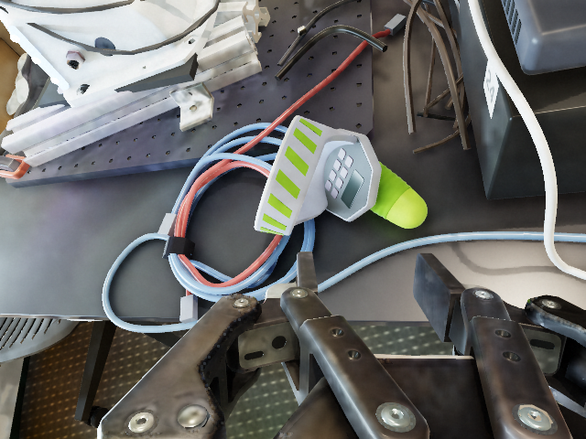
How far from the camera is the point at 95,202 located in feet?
1.35

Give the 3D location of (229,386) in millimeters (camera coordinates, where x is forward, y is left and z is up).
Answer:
(112, 19, -51)

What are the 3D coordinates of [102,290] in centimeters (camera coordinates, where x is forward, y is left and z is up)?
(35.3, 18.3, -6.8)

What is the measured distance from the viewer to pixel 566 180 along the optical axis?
9.37 inches

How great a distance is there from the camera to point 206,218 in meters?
0.35

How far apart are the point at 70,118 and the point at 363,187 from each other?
1.110 feet

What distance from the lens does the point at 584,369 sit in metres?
0.11

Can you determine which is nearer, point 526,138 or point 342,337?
point 342,337

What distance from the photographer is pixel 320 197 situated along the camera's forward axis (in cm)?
30.8

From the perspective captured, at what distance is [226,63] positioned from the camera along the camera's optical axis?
1.321ft

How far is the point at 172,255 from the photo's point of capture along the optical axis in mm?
318

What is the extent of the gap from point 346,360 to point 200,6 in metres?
0.43

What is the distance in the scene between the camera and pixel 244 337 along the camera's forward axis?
0.367ft

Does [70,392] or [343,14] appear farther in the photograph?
[70,392]

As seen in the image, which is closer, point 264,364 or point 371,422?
point 371,422

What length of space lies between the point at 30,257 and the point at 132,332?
2.651 feet

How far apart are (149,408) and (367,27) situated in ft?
1.34

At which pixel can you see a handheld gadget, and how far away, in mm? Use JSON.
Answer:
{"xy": [320, 179], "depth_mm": 307}
